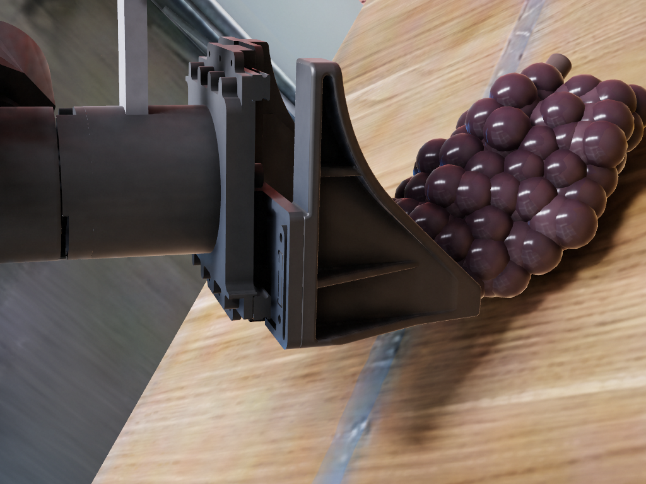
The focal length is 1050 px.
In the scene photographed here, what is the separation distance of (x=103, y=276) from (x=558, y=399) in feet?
5.534

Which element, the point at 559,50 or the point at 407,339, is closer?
the point at 407,339

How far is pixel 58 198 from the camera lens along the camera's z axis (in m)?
0.362

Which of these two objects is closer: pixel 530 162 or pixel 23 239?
pixel 23 239

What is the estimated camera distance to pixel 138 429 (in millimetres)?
613

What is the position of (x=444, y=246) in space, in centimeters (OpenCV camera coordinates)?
(4.7, 0.2, 41.1)

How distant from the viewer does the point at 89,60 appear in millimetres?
2070

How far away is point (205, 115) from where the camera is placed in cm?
38.8

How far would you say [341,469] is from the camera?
0.443 metres

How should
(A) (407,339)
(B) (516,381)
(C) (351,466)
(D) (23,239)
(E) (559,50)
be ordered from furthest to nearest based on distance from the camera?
(E) (559,50) > (A) (407,339) > (C) (351,466) > (B) (516,381) > (D) (23,239)

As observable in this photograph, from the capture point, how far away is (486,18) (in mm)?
653

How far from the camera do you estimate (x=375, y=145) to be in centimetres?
64.4

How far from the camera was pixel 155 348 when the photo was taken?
6.663 ft

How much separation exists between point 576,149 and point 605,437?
4.72 inches

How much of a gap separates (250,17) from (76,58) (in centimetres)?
39.6

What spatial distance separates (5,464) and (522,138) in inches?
61.39

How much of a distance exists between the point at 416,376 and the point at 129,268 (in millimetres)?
1634

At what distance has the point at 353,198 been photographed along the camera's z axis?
1.245 ft

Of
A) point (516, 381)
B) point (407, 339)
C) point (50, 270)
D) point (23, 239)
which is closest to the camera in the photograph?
point (23, 239)

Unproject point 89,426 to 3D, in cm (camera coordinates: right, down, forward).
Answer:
(-42.3, 33.4, 190.4)

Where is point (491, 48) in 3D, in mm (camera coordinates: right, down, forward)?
(99, -114, 619)

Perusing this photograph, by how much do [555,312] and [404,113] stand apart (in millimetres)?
260

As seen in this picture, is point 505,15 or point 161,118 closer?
point 161,118
